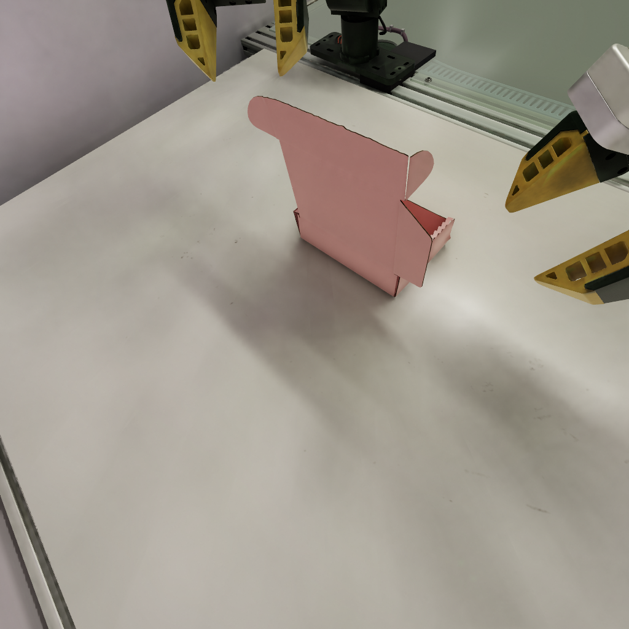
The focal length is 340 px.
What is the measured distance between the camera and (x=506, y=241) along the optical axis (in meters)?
0.403

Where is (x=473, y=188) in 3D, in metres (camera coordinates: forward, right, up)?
(0.451, 0.209, 0.165)

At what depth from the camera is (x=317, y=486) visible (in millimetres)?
302

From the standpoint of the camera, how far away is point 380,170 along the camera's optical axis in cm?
25.9

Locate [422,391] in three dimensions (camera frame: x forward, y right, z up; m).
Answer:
(0.331, 0.104, -0.074)

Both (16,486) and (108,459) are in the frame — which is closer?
(108,459)

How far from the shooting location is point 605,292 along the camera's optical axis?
0.691 ft

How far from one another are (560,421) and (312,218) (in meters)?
0.314

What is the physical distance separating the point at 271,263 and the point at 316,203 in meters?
0.104

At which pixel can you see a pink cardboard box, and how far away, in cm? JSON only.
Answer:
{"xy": [365, 213], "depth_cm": 31.2}

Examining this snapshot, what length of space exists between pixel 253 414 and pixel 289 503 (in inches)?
3.43

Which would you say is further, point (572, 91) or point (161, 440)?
point (161, 440)

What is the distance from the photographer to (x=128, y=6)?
0.601 m

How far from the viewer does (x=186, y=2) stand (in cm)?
29.4

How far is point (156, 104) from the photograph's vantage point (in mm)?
722

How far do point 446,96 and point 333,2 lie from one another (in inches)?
8.86

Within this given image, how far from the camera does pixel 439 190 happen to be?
1.501ft

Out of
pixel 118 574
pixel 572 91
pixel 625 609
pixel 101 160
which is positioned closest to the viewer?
pixel 572 91
